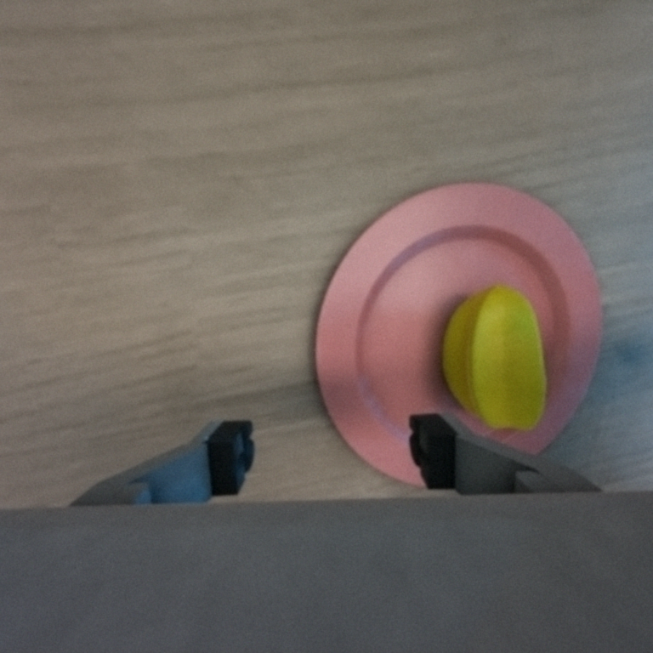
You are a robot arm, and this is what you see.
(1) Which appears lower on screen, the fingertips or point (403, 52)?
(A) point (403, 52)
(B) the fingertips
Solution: B
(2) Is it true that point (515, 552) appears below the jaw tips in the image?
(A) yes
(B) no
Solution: A
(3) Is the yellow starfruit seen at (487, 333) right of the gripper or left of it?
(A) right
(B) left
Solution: A
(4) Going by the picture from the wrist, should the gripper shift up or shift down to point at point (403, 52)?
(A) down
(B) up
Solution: B
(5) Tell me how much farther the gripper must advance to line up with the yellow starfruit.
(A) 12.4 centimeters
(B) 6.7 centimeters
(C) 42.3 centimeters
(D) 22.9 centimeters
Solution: B
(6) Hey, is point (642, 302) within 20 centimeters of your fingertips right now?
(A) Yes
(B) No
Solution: B
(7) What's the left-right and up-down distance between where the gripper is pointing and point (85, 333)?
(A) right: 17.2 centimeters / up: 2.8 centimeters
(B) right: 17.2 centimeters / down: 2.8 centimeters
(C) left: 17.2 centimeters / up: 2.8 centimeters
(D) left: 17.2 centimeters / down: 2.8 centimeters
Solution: C
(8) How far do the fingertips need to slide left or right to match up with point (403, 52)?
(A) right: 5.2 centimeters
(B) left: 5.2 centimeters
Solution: A
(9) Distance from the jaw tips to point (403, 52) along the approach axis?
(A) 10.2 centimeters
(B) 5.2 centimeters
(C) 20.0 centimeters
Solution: A
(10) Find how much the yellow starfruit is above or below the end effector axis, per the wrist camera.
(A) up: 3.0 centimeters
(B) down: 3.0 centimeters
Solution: A
